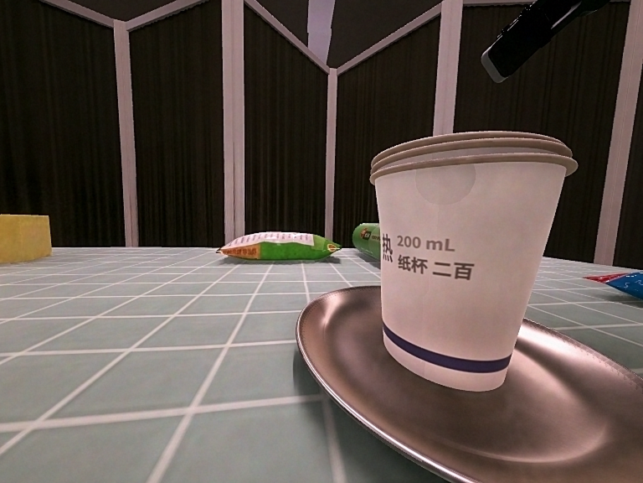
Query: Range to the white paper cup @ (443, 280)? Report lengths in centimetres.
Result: approximately 7.6 cm
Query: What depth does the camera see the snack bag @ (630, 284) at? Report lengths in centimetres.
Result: approximately 18.7 cm
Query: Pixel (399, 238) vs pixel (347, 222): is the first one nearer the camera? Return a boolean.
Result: true
